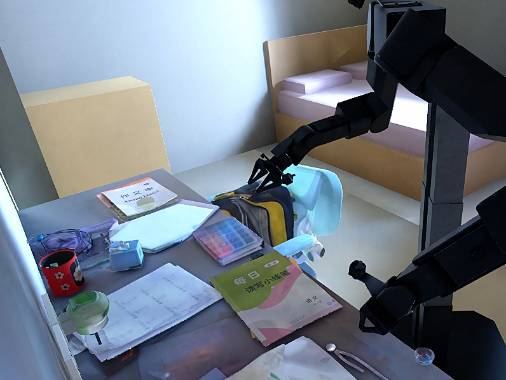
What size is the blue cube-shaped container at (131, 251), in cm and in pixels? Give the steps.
Real size ≈ 7.9 cm
Opposite edges: (124, 241), (128, 269)
Size in the image = √((128 - 124)² + (269 - 241)²) = 28 px
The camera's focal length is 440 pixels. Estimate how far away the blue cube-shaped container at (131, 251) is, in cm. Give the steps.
Depth = focal length · real size / size in the image = 440 · 7.9 / 28 = 124.1 cm
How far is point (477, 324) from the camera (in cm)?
163.8
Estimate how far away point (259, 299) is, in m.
1.04
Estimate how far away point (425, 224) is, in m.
1.21
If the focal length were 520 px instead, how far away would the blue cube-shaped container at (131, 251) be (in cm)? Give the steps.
Depth = focal length · real size / size in the image = 520 · 7.9 / 28 = 146.7 cm
